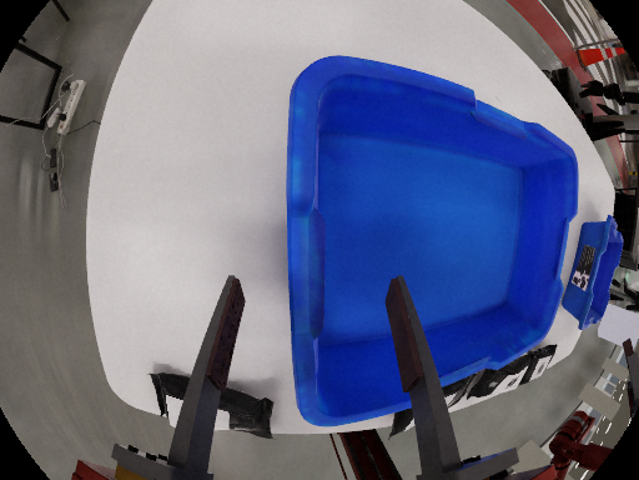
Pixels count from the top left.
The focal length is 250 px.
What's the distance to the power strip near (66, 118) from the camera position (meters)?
0.590 meters
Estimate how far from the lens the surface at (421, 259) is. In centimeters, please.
22.2 centimeters
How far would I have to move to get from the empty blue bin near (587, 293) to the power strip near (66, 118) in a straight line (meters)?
1.801 meters
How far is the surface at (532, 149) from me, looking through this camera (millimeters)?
172 millimeters
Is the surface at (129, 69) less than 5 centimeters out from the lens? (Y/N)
N
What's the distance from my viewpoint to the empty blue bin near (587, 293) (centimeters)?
27.4 centimeters
